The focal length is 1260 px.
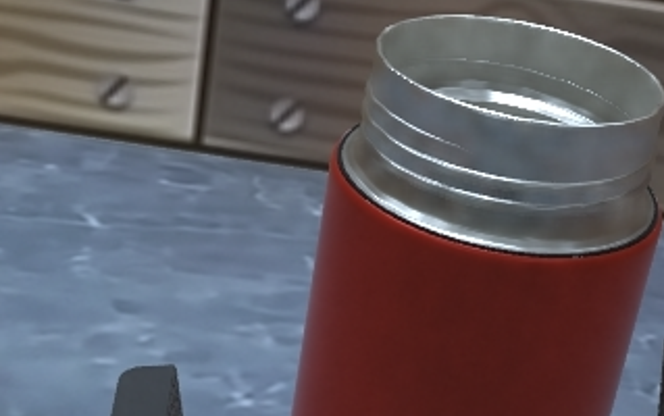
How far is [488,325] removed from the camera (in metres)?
0.223

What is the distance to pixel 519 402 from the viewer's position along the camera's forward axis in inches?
9.08

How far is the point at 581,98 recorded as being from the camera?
25.8cm

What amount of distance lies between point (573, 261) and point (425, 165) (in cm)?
3.1

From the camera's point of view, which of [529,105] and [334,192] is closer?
[334,192]

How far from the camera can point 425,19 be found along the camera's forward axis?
0.828 feet

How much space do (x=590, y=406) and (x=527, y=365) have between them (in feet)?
0.070

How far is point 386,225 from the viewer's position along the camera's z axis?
22.4cm

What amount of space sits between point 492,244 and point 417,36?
54 mm

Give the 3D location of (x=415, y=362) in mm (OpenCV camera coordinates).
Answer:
(15, 28, 230)

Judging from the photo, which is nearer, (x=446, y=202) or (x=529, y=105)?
(x=446, y=202)

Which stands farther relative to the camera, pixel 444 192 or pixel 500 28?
pixel 500 28

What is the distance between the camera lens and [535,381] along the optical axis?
22.9cm

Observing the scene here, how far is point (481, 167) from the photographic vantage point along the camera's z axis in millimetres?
216

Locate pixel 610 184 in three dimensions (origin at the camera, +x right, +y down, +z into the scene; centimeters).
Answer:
(4.9, -0.4, 22.0)

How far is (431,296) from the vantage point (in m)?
0.223

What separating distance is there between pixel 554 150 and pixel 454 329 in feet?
0.121

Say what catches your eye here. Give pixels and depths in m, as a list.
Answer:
- red thermos bottle (423, 325): 0.226 m
